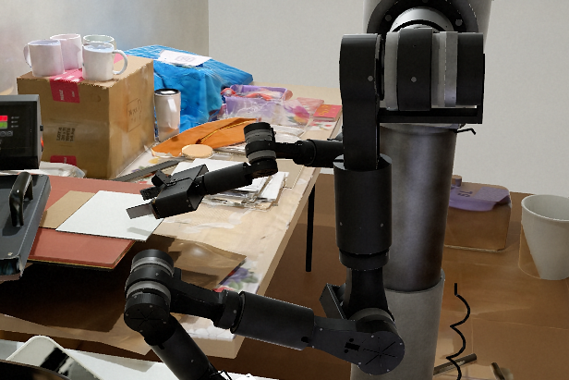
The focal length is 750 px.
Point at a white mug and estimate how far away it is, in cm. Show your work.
Position in the image: (100, 58)
Endpoints: (82, 61), (127, 61)
Apparent span = 127 − 82 = 45 px
True span ≈ 11.5 cm
Distance = focal length × true span ÷ apparent span = 750 × 11.5 ÷ 45 = 191.7 cm
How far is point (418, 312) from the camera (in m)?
1.496
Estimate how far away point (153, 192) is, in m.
1.619
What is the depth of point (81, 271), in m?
1.596
